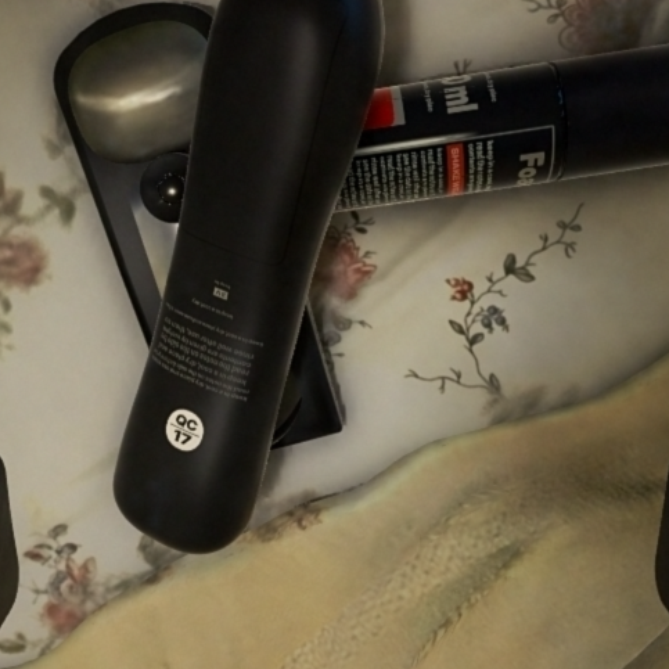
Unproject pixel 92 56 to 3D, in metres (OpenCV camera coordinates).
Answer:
(-0.075, -0.086, 0.249)

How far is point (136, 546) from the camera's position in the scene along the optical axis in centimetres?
30.4

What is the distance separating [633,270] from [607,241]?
0.044 ft

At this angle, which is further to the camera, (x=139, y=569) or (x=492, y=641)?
(x=139, y=569)

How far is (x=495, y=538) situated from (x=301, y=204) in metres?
0.132

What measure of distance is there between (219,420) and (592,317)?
0.128 metres

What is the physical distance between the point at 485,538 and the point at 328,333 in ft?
0.290

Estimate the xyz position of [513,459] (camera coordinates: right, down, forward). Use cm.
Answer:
(6.2, 4.3, 27.9)

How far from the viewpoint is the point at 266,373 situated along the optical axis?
0.243 meters

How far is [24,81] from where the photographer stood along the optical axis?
262mm

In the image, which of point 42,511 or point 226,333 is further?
point 42,511

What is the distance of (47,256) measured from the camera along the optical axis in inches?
11.11

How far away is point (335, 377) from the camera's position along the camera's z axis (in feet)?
0.939

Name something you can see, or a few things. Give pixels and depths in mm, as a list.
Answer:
- black remote control (236, 280): 232 mm

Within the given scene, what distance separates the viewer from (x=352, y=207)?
24.9 centimetres

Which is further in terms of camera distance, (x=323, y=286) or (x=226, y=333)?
(x=323, y=286)

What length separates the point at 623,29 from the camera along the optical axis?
25.4cm

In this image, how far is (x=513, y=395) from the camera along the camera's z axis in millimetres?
280
